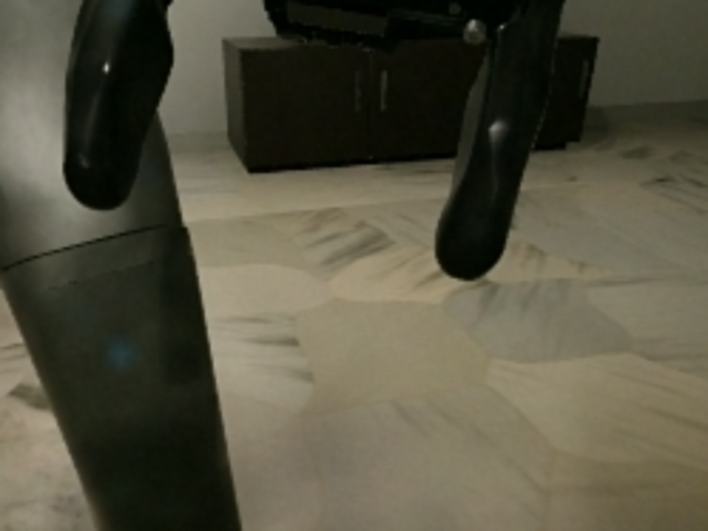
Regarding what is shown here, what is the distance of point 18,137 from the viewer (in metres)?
0.244

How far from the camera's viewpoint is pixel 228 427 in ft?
3.361

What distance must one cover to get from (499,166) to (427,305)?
1.323 meters

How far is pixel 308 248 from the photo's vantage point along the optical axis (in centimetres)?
172.6

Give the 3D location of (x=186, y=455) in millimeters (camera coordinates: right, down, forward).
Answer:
(-76, 86, 274)

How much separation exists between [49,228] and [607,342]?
1.260 m

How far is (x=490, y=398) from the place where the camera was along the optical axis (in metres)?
1.129

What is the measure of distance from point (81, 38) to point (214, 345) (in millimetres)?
1159

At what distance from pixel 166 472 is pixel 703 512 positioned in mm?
889

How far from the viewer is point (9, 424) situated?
1.004 meters

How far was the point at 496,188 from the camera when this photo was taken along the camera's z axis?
13.1 cm

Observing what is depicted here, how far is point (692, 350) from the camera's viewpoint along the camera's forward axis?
4.278 feet

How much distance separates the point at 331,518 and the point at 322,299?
653 mm

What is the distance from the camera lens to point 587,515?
89.1 cm

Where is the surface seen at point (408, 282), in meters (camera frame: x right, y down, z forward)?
(0.124, 0.045, 1.549)

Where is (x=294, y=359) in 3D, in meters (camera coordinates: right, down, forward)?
(-0.121, 0.186, 1.220)

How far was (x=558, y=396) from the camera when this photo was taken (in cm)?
114.5
